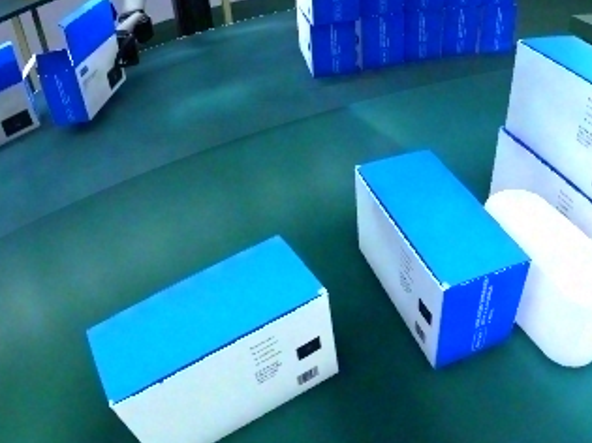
the depth at the blue box at (x=448, y=290), in m?
Answer:
0.367 m.
camera to the surface at (x=200, y=0) distance pls
Give it in m.
Answer:
1.482 m.
Distance of the surface at (x=77, y=205) from the lens, in m?
Answer:
0.725 m.
I'm trying to tell which is farther from the camera, the surface at (x=555, y=166) or the surface at (x=329, y=89).
Answer:
The surface at (x=329, y=89).
Distance from the blue box at (x=448, y=290) to the surface at (x=77, y=205), in m?
Answer:
0.572 m.
Estimate the distance between the camera and the surface at (x=553, y=335). Give it in m.
Answer:
0.402 m.
